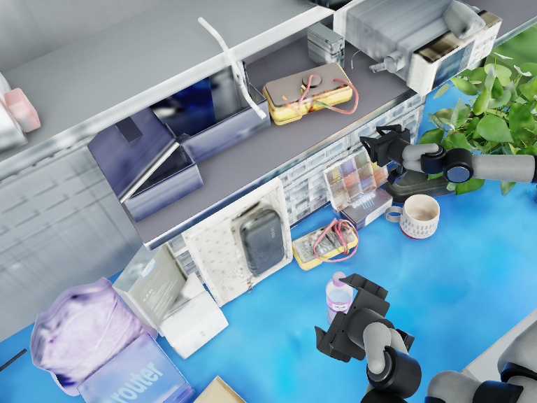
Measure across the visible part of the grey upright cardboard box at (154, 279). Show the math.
Physical size: about 15.6 cm
Opposite edges: (132, 309), (174, 254)
Size in the image = sqrt((174 - 132)^2 + (309 - 254)^2) = 69 px
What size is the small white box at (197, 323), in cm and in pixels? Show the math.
Physical size: about 14.2 cm
Opposite edges: (169, 343), (219, 308)
Size in the image = sqrt((219 - 169)^2 + (343 - 308)^2) = 61 px
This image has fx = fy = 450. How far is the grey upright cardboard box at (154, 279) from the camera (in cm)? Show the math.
Distance from the camera = focal length * physical size / size in the image = 450 * 15.6 / 69 = 101.7 cm
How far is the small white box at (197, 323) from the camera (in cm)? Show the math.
Distance from the camera = focal length * physical size / size in the image = 450 * 14.2 / 61 = 104.8 cm
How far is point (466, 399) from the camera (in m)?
0.707
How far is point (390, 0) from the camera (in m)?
0.996
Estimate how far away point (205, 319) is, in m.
1.098
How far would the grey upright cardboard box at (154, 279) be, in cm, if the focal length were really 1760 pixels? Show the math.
Distance from the camera = focal length * physical size / size in the image = 1760 * 15.6 / 69 = 397.9 cm
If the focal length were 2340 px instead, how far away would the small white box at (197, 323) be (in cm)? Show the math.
Distance from the camera = focal length * physical size / size in the image = 2340 * 14.2 / 61 = 544.7 cm
